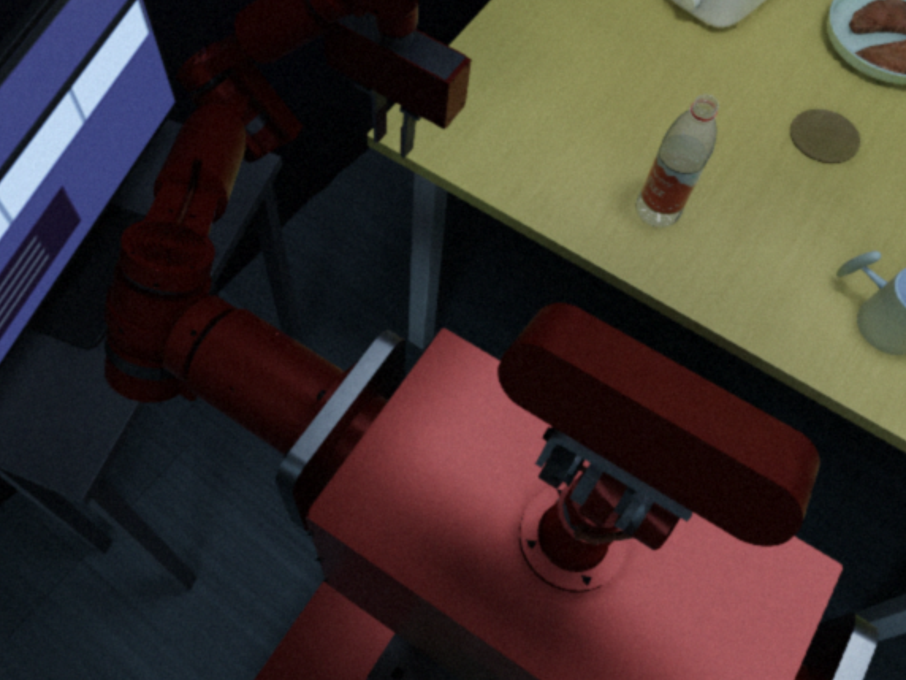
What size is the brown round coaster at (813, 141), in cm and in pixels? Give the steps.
Physical span ≈ 10.2 cm
Edges: (790, 136), (859, 136)
Span in the image = 859 - 790 = 69 px
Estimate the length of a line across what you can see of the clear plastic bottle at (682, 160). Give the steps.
Physical span ≈ 6.0 cm
Edges: (659, 149), (702, 171)
Span in the image = sqrt((702 - 659)^2 + (171 - 149)^2) = 48 px
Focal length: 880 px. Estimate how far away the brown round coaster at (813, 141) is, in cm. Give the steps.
Depth = focal length * physical span / span in the image = 880 * 10.2 / 69 = 130.1 cm
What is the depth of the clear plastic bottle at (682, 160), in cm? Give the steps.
Depth = focal length * physical span / span in the image = 880 * 6.0 / 48 = 110.0 cm
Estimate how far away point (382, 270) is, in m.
2.070
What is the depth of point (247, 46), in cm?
88.1
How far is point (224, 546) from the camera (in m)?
1.770
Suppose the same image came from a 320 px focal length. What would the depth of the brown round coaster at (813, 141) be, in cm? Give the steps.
Depth = focal length * physical span / span in the image = 320 * 10.2 / 69 = 47.3 cm
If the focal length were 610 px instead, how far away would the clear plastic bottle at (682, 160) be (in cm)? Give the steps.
Depth = focal length * physical span / span in the image = 610 * 6.0 / 48 = 76.2 cm
